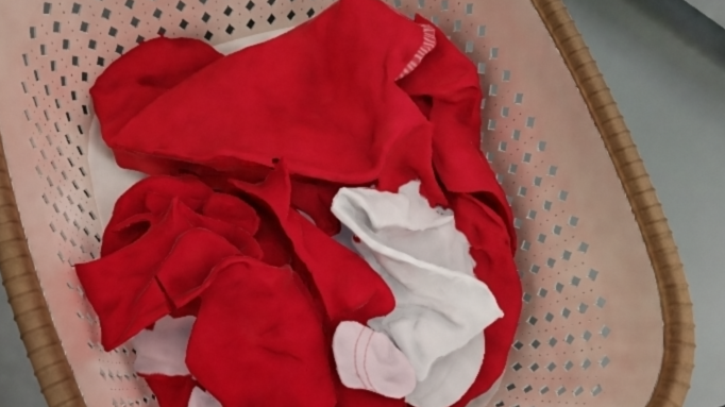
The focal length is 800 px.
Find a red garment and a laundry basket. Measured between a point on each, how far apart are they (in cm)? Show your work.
Red garment: pixel (283, 307), depth: about 33.9 cm
Laundry basket: pixel (628, 278), depth: about 32.9 cm
Offset in the image plane: about 14.4 cm
Depth offset = 33.9 - 32.9 = 1.0 cm
Straight-line distance = sqrt(offset in the image plane^2 + depth offset^2) = sqrt(14.4^2 + 1.0^2) = 14.4 cm
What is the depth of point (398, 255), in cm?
34.9
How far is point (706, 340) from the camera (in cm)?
46.9
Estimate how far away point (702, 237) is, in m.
0.487
